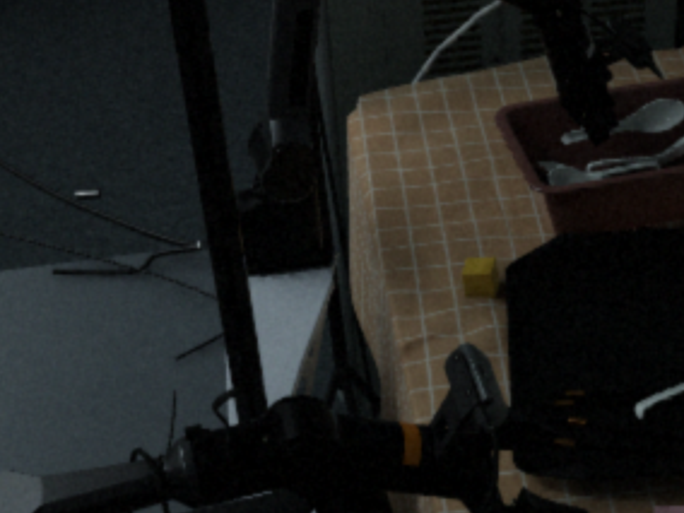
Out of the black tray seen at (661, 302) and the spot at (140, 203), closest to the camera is the black tray seen at (661, 302).
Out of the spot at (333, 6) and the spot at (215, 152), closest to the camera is the spot at (215, 152).
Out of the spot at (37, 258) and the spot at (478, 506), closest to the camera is the spot at (478, 506).
